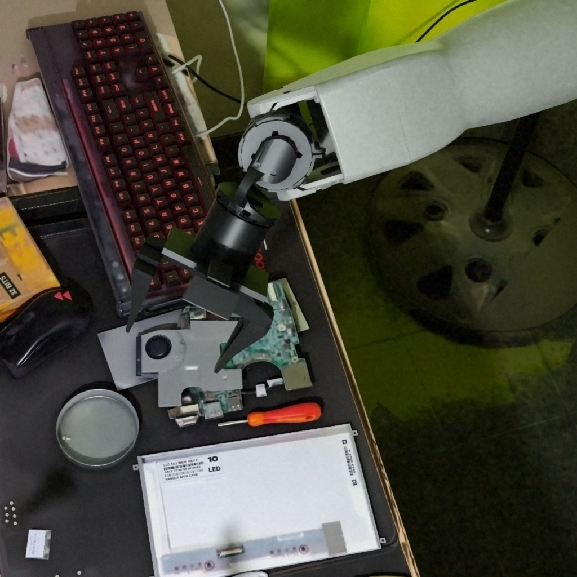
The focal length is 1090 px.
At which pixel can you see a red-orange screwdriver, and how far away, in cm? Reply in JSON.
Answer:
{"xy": [299, 412], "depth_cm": 119.3}

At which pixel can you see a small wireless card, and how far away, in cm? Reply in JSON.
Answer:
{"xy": [38, 537], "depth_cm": 111.3}

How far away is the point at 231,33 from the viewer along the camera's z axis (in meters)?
1.62

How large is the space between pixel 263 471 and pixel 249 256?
29.8 centimetres

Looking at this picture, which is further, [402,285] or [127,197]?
[402,285]

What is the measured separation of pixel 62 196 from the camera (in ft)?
4.37

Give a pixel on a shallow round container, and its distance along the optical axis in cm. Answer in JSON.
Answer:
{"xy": [103, 415], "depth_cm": 119.4}

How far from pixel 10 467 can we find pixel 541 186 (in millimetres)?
1413

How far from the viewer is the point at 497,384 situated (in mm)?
2076

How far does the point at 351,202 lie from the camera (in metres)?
2.28

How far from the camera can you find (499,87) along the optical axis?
3.083 feet

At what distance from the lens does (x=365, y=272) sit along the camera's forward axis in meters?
2.19

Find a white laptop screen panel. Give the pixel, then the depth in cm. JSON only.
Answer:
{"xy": [252, 514], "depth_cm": 114.4}

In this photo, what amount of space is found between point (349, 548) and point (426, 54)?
0.52 metres

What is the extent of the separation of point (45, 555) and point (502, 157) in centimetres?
146.8

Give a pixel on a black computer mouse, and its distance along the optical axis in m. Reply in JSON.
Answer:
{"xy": [38, 343], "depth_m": 1.200}

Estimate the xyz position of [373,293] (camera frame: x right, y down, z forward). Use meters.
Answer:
(0.170, 0.010, 2.164)

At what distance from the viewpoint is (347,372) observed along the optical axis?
49.24 inches

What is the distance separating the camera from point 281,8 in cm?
186.4

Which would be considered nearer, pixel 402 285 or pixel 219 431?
pixel 219 431

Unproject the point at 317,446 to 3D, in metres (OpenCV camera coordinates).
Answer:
(0.032, 0.173, 1.191)

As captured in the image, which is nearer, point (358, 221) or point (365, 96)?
point (365, 96)
